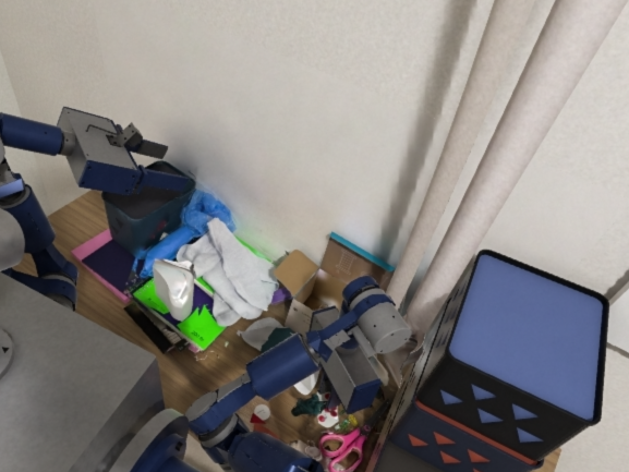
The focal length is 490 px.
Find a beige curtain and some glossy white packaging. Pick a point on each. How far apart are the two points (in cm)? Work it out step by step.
Beige curtain: at (576, 15), depth ≈ 43.5 cm
Glossy white packaging: at (167, 271), depth ≈ 95.2 cm
Offset in the image plane ≈ 51.2 cm
Depth offset = 95.2 - 43.5 = 51.7 cm
Straight-line distance = √(offset in the image plane² + depth offset²) = √(51.2² + 51.7²) = 72.8 cm
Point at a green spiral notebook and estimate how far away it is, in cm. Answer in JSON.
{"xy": [197, 334], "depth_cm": 98.4}
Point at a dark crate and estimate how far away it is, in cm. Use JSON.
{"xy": [168, 215], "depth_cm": 109.1}
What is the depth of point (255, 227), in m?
1.114
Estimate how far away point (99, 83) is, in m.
1.182
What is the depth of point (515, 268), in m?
0.691
